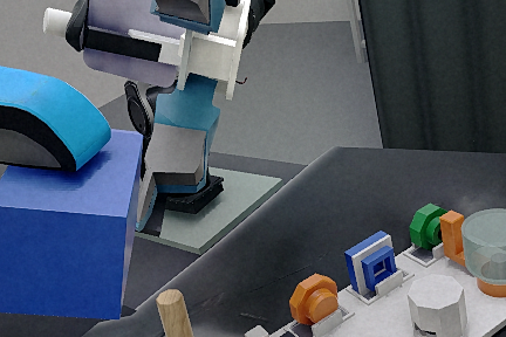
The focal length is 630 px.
Please check if the orange lid seen at (316, 289)'s width goes beyond 100 mm.
nope
Work out which of the orange lid seen at (316, 289) and the blue container is closer to the camera.
blue container
Edge to edge, how wide is the blue lid seen at (366, 263)? In millimeters, please. Digits only.
47
